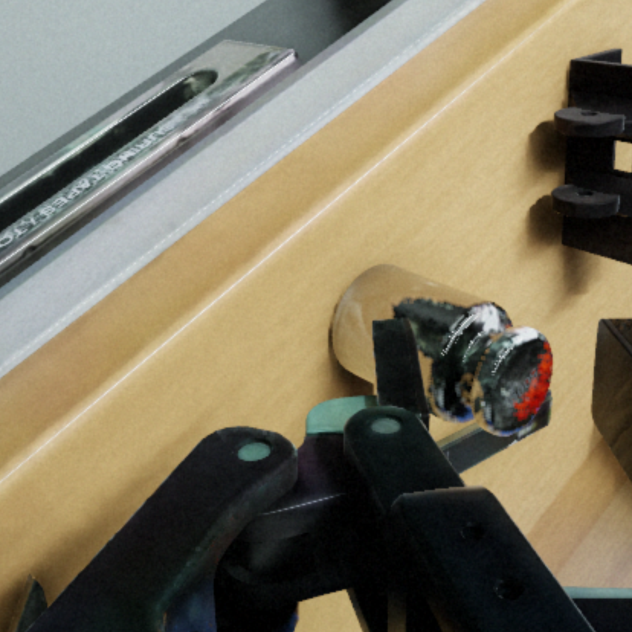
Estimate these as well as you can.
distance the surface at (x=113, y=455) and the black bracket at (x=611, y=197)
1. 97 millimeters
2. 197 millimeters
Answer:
2
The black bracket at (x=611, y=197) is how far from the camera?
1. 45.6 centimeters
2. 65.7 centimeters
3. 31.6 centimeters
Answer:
3
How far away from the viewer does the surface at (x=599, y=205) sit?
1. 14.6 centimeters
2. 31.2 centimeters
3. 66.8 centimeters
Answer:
2
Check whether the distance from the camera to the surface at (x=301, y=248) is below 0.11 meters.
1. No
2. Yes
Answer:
1
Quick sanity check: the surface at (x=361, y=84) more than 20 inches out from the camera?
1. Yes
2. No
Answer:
2
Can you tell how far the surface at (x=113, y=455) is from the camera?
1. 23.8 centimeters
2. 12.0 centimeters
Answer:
1
